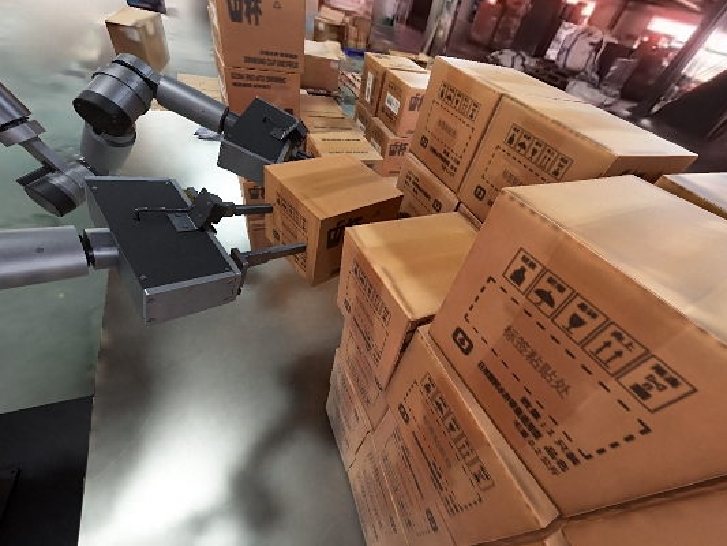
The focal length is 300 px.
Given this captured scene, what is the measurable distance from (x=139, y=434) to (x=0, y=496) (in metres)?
0.58

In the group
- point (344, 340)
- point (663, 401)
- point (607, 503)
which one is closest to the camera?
point (663, 401)

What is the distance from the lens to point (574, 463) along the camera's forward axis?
0.14m

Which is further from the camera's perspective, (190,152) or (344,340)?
(190,152)

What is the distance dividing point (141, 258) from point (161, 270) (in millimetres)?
20

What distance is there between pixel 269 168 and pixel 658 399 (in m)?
0.42

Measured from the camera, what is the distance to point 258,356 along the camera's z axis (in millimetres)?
696

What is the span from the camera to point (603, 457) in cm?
12.3

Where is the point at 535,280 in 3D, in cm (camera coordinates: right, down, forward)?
(8.1, 0.4, 13.5)

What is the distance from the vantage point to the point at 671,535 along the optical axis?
10.2 cm

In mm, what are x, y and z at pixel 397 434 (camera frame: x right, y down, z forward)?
(37, 170, 310)

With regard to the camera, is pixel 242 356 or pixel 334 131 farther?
pixel 334 131

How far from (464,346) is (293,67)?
0.66 meters

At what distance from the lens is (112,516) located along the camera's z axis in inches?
19.05

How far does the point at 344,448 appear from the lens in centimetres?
54.7

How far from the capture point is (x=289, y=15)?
0.55 metres

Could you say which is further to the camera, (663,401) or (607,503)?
(607,503)

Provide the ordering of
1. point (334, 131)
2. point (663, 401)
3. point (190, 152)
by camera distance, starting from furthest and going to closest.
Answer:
point (190, 152)
point (334, 131)
point (663, 401)

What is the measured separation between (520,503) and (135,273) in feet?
1.02

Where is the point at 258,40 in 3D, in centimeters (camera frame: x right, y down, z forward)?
(-18.8, -42.3, 55.6)

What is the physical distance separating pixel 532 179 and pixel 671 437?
0.24 m

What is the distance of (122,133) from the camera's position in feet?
1.34

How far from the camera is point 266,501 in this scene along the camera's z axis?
0.52 metres
